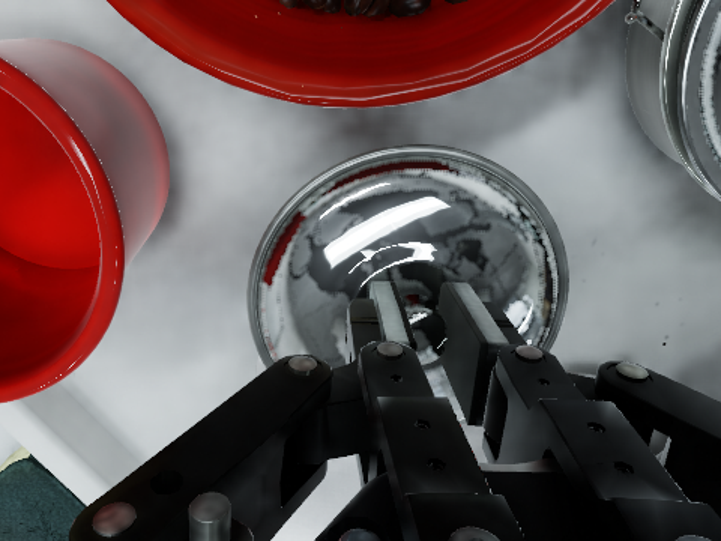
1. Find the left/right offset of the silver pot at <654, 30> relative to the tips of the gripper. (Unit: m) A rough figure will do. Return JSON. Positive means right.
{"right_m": 0.06}
